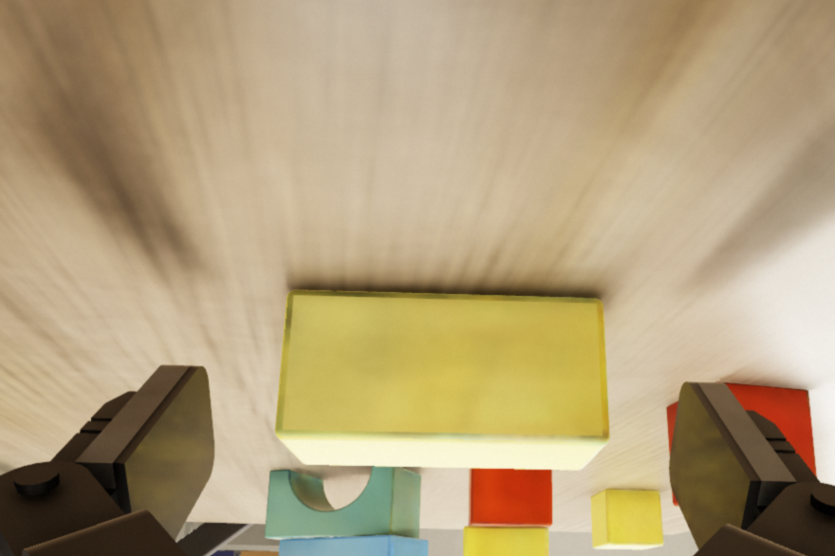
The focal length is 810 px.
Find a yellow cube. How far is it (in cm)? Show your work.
Position in the image: (613, 507)
Endpoints: (627, 488), (627, 549)
Size in pixels = 549 - 488 = 61 px
Actual size ≈ 3.2 cm
Depth = focal length · actual size / size in pixels = 810 · 3.2 / 61 = 42.5 cm
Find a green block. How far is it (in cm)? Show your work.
Position in the image: (397, 497)
Endpoints: (267, 503), (420, 502)
Size in pixels = √((420 - 267)² + (503 - 502)²) = 153 px
Actual size ≈ 6.7 cm
Depth = focal length · actual size / size in pixels = 810 · 6.7 / 153 = 35.5 cm
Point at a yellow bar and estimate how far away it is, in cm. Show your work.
Position in the image: (341, 361)
Endpoints: (280, 376), (607, 384)
Size in pixels = √((607 - 280)² + (384 - 376)²) = 327 px
Actual size ≈ 6.0 cm
Depth = focal length · actual size / size in pixels = 810 · 6.0 / 327 = 14.9 cm
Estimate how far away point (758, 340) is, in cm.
18.2
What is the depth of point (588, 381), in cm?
15.1
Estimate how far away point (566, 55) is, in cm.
8.9
